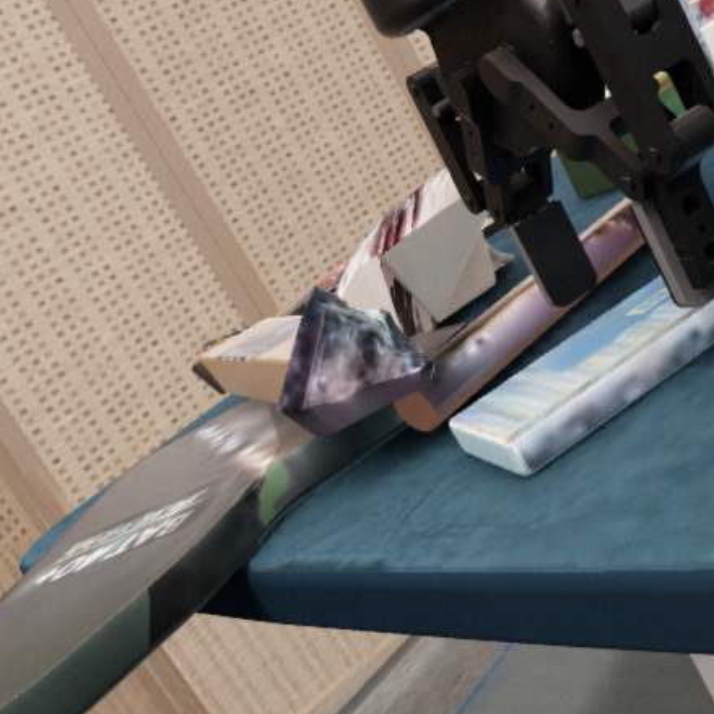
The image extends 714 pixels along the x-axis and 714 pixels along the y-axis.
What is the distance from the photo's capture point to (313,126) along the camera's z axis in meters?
1.712

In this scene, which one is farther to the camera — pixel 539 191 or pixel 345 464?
pixel 345 464

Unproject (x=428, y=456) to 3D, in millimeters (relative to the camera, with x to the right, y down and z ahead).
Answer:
(28, 38, 365)

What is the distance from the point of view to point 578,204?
678 millimetres

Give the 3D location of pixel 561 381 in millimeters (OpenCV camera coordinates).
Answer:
(70, 8, 315)

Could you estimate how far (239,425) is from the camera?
1.631 feet

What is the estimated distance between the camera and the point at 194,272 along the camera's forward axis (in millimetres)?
1603

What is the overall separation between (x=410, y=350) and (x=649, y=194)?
0.395 ft

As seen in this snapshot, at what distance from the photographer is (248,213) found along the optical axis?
1655 millimetres

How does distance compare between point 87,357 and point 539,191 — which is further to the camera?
point 87,357

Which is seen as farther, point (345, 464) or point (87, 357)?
point (87, 357)

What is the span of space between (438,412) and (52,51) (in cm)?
133.9

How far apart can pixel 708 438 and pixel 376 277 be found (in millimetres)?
272

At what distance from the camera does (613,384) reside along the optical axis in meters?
0.301

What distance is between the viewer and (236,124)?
1.654 meters

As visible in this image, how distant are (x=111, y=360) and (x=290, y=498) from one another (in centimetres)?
117.3

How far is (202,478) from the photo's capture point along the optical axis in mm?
436
